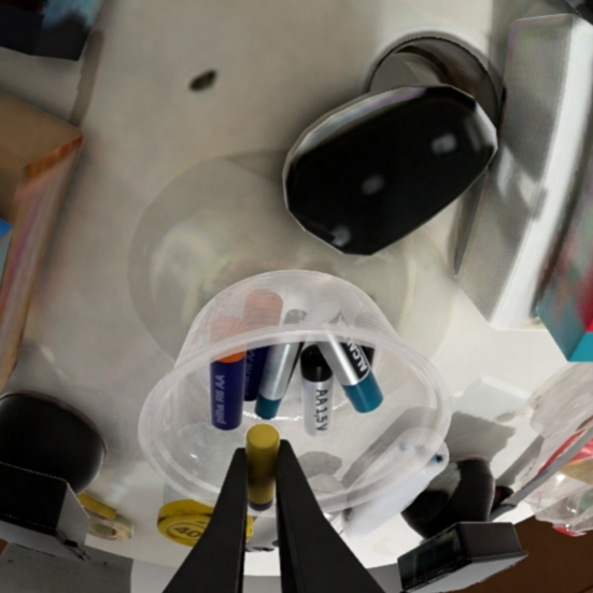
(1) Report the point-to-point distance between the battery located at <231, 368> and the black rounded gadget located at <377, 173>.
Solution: approx. 0.077 meters
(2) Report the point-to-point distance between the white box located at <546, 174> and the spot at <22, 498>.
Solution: approx. 0.217 meters
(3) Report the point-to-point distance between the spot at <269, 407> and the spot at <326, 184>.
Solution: approx. 0.085 meters
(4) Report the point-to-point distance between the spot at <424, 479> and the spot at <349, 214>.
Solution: approx. 0.142 meters
